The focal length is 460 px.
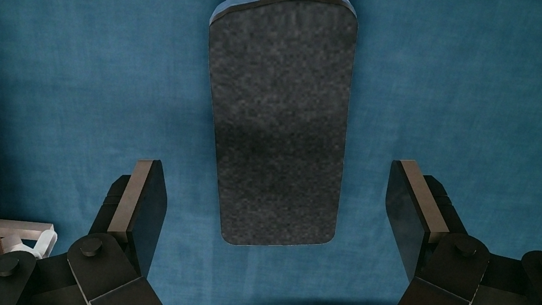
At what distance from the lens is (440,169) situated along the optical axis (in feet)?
0.73

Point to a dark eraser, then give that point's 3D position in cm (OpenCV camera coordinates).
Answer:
[289, 104], at (0.7, -1.9, 17.8)

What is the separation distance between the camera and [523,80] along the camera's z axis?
0.20 metres

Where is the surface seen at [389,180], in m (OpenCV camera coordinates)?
(0.041, 0.010, 0.158)

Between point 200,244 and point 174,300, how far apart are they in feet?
0.16

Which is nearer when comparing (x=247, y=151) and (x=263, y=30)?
(x=263, y=30)

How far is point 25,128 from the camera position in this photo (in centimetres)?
21.3

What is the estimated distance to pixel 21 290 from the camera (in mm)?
105

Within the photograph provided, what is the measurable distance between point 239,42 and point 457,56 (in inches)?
3.67

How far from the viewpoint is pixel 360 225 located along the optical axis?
0.798 ft

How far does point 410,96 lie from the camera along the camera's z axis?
0.20m

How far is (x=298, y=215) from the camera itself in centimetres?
20.8

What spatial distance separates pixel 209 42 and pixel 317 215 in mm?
91

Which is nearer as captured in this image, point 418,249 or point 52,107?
point 418,249

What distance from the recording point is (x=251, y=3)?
16.4 cm

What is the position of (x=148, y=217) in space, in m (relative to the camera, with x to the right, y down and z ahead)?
(-0.037, 0.020, 0.140)

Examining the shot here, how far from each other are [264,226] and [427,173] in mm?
84

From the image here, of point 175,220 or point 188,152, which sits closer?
point 188,152
